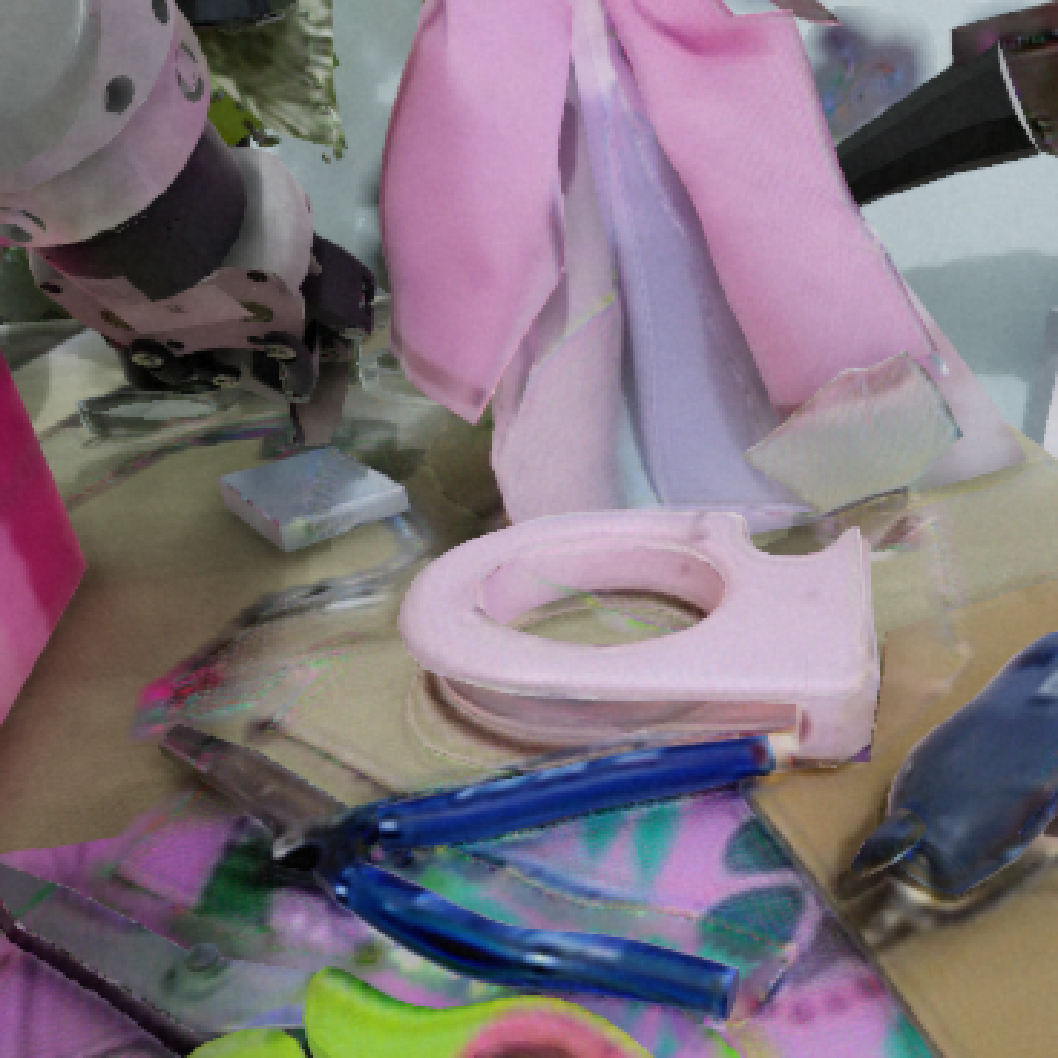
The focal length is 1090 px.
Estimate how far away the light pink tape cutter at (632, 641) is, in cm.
29.2
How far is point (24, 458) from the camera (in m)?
0.341
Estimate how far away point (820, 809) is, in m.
0.267
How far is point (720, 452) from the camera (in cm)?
36.2
